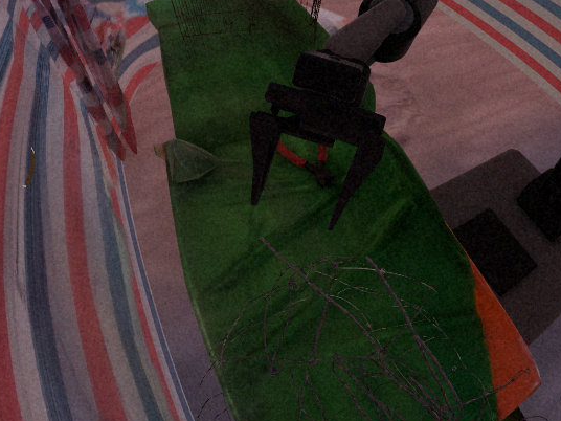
Between the red handled pliers at pixel column 320, row 174 and the spot at column 560, row 239, the lens is nearest to the red handled pliers at pixel column 320, row 174.
The distance from the camera to the spot at column 557, row 289 is 752 mm.
Looking through the camera, the spot at column 257, row 196 is about 336 mm away.
